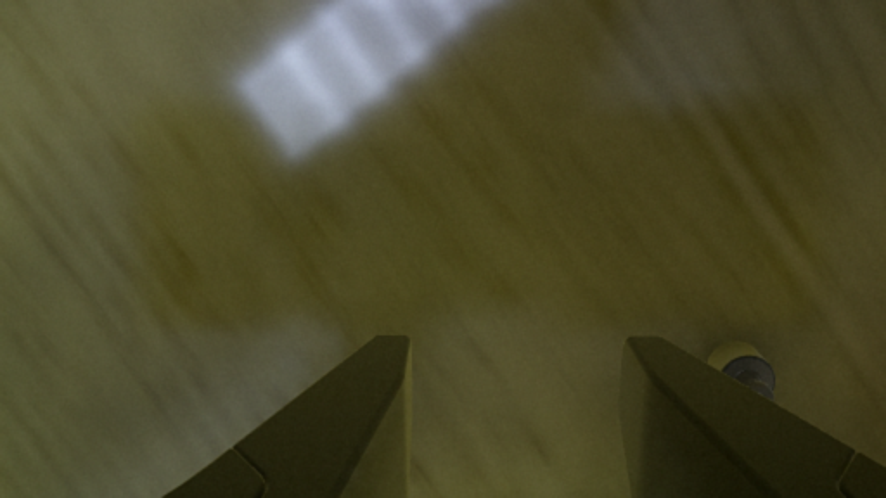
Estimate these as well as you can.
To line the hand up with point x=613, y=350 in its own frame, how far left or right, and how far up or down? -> 1.8 centimeters right / 1.5 centimeters down.
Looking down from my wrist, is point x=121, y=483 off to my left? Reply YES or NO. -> YES.
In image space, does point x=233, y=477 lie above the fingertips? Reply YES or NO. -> NO.
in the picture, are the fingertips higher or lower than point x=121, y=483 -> Higher.
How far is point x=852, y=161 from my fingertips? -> 6.7 centimeters.
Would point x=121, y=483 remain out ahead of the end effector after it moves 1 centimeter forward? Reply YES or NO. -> YES.
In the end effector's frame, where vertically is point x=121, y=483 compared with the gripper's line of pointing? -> 3.8 centimeters down.
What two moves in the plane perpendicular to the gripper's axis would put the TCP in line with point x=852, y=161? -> 5.2 centimeters right / 1.4 centimeters up.
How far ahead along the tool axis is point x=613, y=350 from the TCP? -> 3.5 centimeters.
